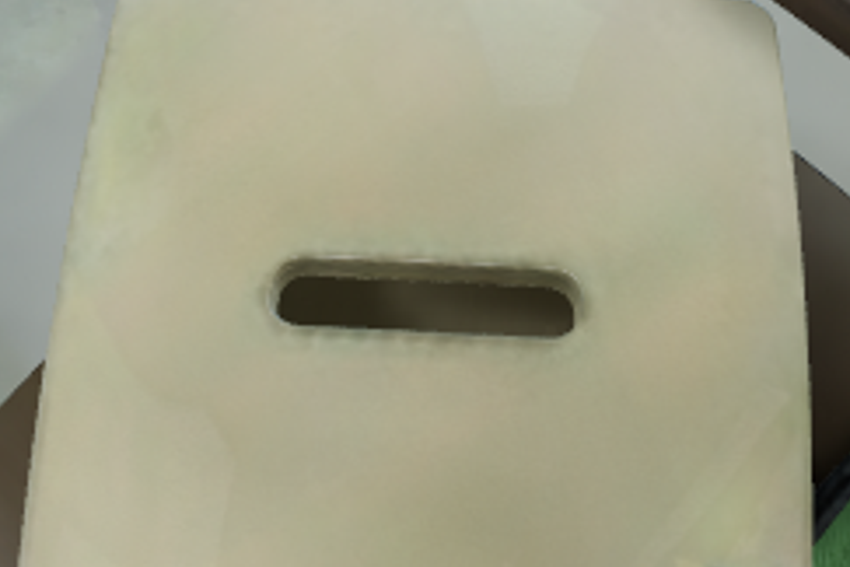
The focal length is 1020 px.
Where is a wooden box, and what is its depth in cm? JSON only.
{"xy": [582, 421], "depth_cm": 18.4}
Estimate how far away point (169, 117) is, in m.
0.206
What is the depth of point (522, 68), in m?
0.205
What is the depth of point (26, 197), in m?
1.136
